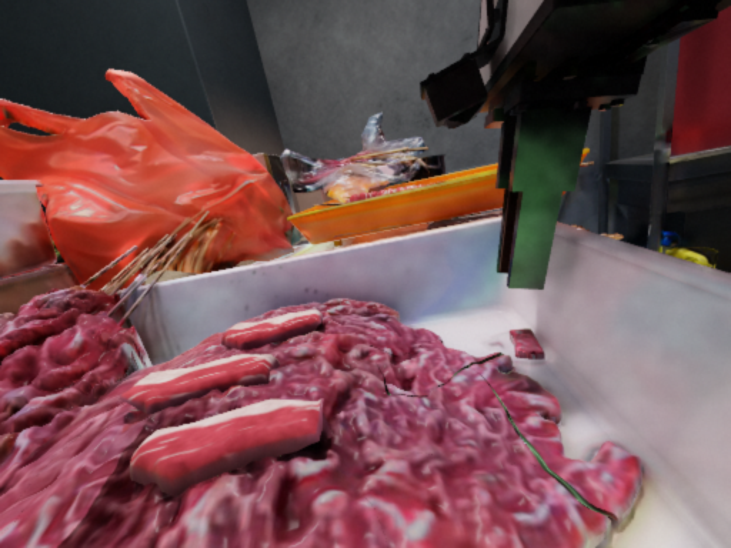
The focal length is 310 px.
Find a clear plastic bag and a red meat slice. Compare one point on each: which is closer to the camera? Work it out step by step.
Clear plastic bag: pixel (310, 170), depth: about 61.6 cm
Red meat slice: pixel (200, 453), depth: about 8.9 cm
Depths: 8.9 < 61.6
Answer: red meat slice
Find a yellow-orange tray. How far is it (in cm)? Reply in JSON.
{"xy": [454, 190], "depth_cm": 34.5}
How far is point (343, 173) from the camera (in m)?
0.544
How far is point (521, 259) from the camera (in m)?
0.148
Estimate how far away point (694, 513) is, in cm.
8.4
